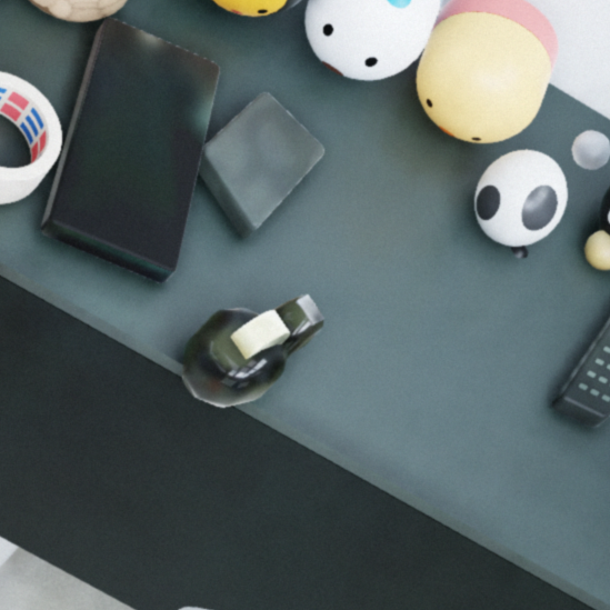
The black box seen at column 135, row 101 lies at roughly 2.2 m from the camera.
Going straight from the white egg-shaped ornament seen at column 372, row 9 to the spot at pixel column 278, row 33 covers 0.1 m.
The photo places the dark grey flat box seen at column 259, row 175 at a depth of 2.2 m.
Relative to the camera, the spot at pixel column 536, row 383 sits at a depth of 2.2 m.
The distance from the camera to the spot at pixel column 239, row 571 is 2.3 m.
The range from the camera to the yellow egg-shaped ornament seen at column 475, row 101 is 2.2 m.
The spot at pixel column 278, row 33 is at a depth of 2.3 m.
